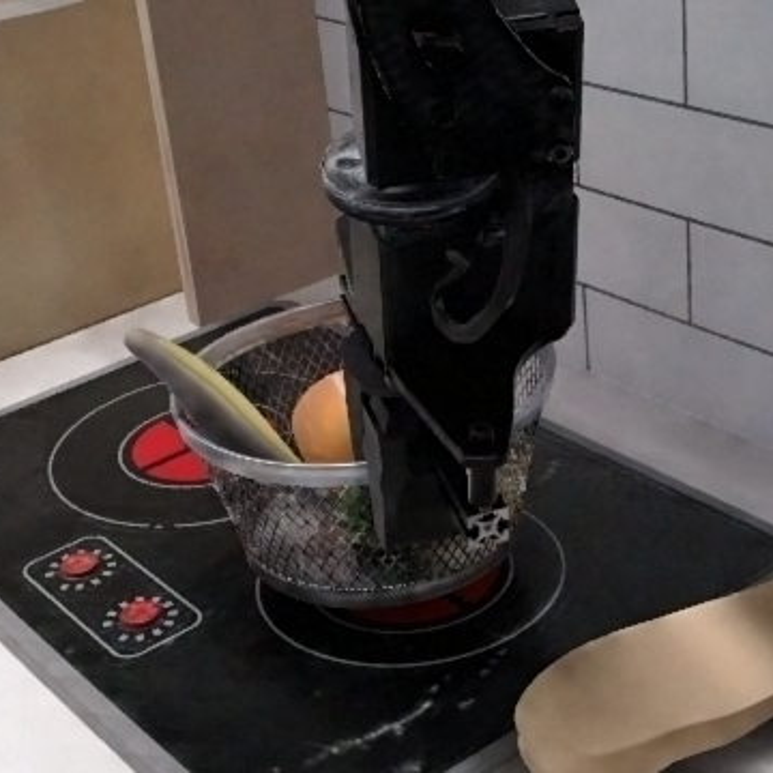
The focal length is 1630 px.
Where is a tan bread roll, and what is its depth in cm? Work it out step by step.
Location: (720, 696)
Edge pixels: (668, 614), (721, 746)
Size in the image = √((721 − 668)² + (746 − 614)²) = 142 px
Real size ≈ 3.4 cm
Distance from the camera = focal length × real size / size in the image = 1630 × 3.4 / 142 = 39.0 cm
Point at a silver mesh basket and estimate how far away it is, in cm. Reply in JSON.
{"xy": [316, 572], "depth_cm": 45.9}
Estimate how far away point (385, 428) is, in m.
0.381
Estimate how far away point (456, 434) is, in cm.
35.2
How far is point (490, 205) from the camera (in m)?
0.351
